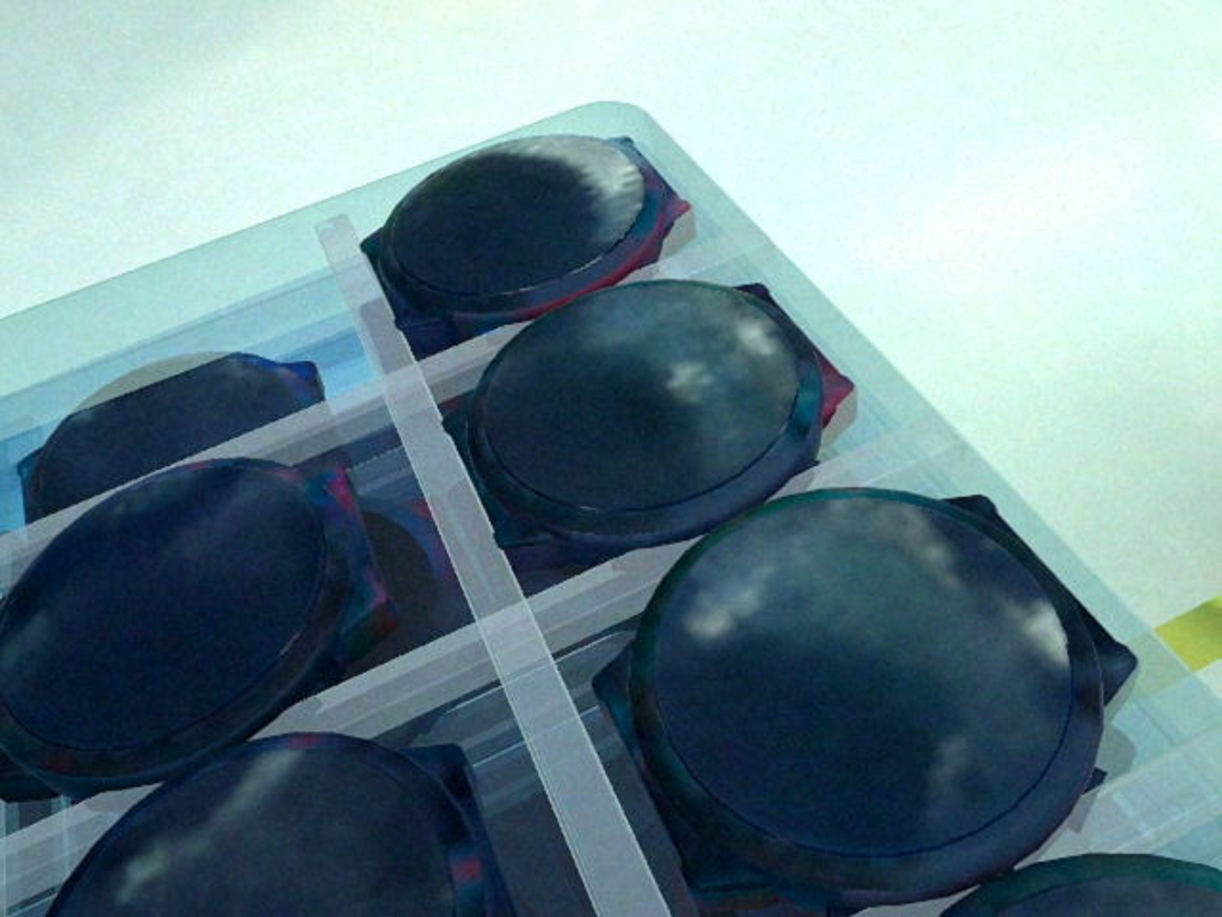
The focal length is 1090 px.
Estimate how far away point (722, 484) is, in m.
0.147
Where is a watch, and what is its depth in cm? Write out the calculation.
Position in the image: (476, 276)
Edge pixels: (381, 288), (656, 170)
Apparent span = sqrt((656 - 381)^2 + (288 - 170)^2) = 299 px
Physical span ≈ 5.5 cm
Depth = focal length * physical span / apparent span = 1090 * 5.5 / 299 = 20.1 cm
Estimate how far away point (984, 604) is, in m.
0.127
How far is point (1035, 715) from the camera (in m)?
0.117
